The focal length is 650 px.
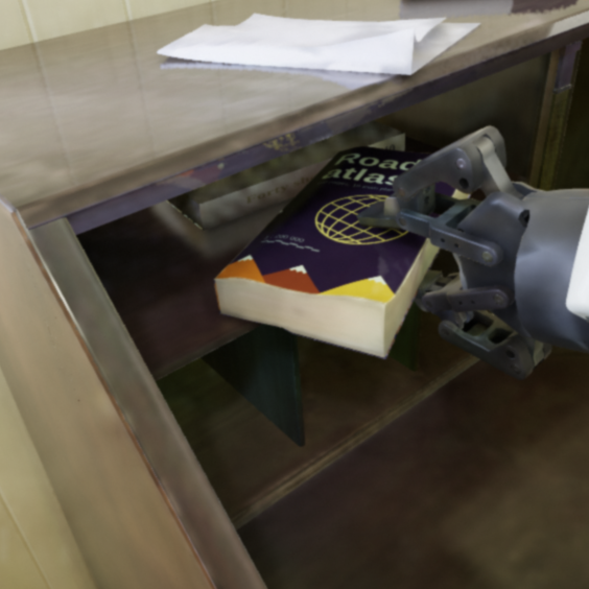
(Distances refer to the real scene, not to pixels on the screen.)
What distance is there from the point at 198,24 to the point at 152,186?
0.260 metres

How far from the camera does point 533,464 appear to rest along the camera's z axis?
0.452 m

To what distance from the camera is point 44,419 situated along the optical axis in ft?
1.540

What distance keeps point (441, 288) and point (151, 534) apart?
20.9 cm

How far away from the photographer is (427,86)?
0.376 metres

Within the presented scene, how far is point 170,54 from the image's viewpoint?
16.32 inches

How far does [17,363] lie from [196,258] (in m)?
0.153

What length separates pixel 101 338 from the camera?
25.6 cm

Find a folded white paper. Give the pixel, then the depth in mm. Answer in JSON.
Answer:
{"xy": [419, 39], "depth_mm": 392}

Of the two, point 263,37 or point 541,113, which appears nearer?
point 263,37

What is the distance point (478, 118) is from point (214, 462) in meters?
0.337

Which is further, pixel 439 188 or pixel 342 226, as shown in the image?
pixel 439 188

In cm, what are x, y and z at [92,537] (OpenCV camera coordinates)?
(-17.5, 21.0, 55.3)

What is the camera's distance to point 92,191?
10.69 inches

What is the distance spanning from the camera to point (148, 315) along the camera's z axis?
1.286 ft

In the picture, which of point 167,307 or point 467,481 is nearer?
point 167,307

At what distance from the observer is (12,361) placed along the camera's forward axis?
48.4 cm

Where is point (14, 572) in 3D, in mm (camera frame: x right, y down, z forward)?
(-316, 314, 719)
